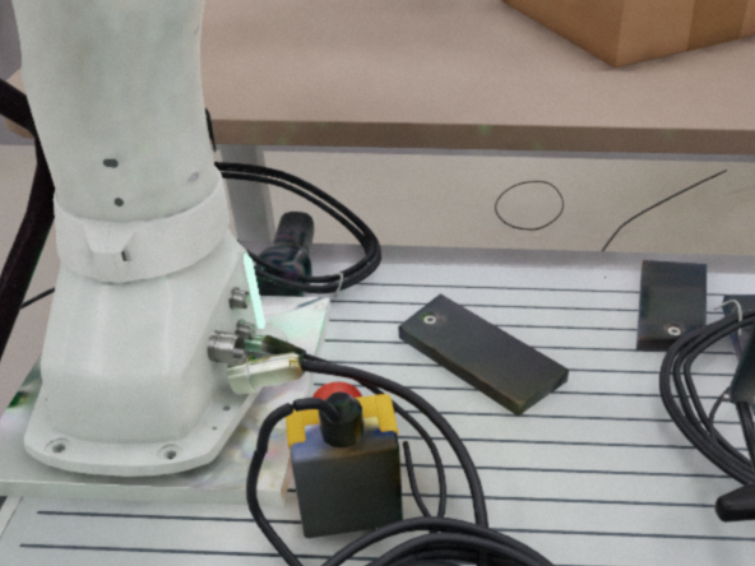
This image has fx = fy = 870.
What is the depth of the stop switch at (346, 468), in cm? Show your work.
Real size ≈ 11.0 cm
Edge pixels: (334, 381), (356, 531)
Size in pixels = sqrt((356 - 334)^2 + (531 - 381)^2) = 152 px
Distance = focal length * real size / size in pixels = 870 * 11.0 / 152 = 63.0 cm
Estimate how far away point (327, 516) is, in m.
0.584
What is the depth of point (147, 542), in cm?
59.6
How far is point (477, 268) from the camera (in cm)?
85.0
